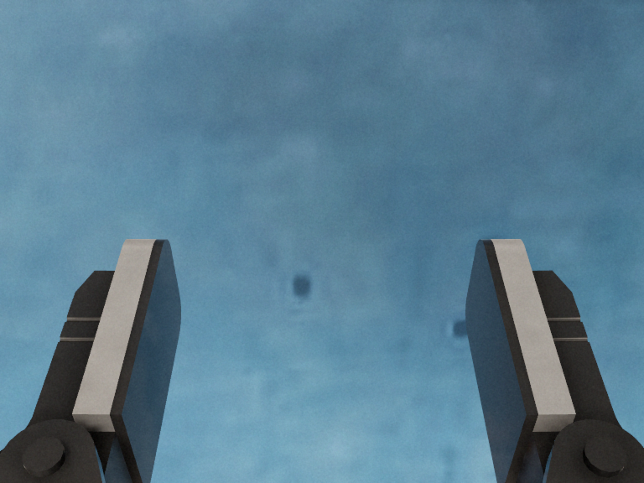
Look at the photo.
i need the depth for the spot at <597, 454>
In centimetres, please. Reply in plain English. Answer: Approximately 9.4 cm.
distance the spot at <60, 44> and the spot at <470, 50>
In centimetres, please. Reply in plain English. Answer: They're about 13.6 cm apart.
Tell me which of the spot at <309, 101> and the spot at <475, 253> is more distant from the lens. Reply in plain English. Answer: The spot at <309, 101> sits farther back.
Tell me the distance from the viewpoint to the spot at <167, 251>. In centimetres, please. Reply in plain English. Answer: Looks like 12.9 cm.
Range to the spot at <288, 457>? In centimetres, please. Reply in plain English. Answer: It's roughly 29.7 cm from the lens.
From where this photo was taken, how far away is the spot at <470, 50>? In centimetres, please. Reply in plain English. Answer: The spot at <470, 50> sits about 25.4 cm away.
